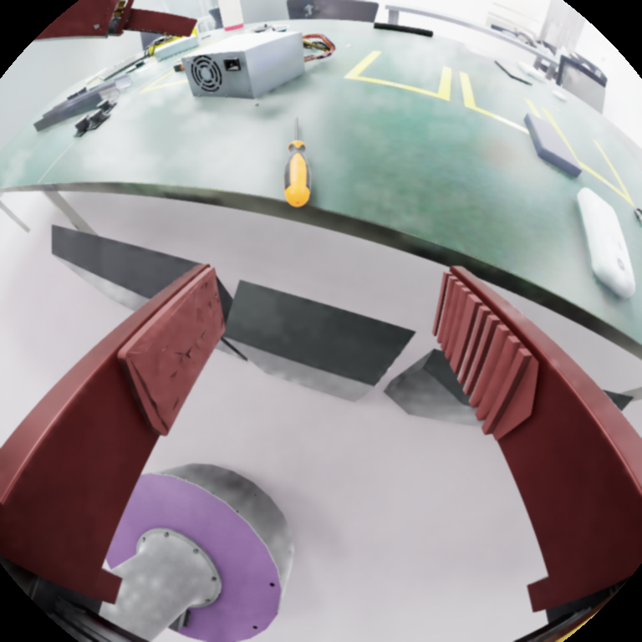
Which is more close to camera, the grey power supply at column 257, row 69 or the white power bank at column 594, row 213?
the white power bank
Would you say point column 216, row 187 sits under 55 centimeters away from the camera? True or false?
true
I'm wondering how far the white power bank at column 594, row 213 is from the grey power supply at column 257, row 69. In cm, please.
49.3 centimeters
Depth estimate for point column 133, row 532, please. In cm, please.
46.8 centimeters
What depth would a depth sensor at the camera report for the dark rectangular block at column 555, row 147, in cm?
25.7 centimeters
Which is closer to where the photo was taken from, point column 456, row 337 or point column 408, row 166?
point column 456, row 337
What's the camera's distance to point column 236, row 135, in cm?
27.8 centimeters
